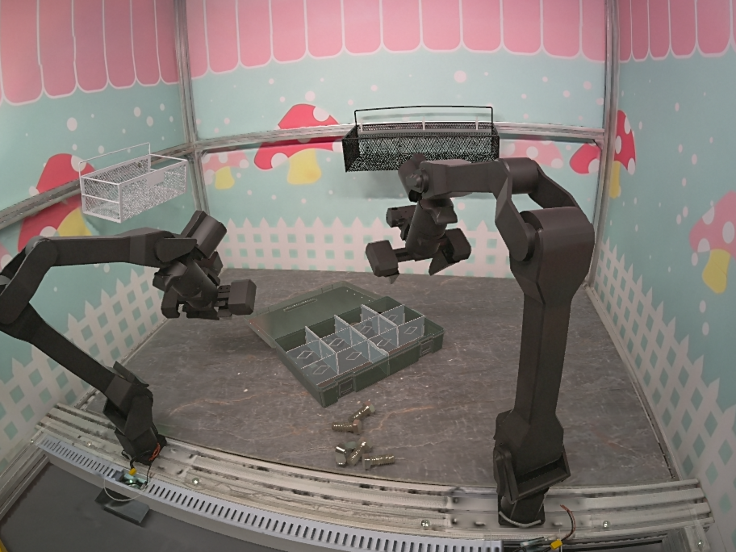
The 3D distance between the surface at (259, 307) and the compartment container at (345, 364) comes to 0.372 m.
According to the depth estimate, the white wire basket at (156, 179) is 0.827 m from the camera.
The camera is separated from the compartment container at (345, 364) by 0.777 m.
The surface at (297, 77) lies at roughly 1.055 m from the camera.
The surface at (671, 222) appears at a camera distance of 0.627 m.
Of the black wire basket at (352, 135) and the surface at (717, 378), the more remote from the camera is the black wire basket at (352, 135).
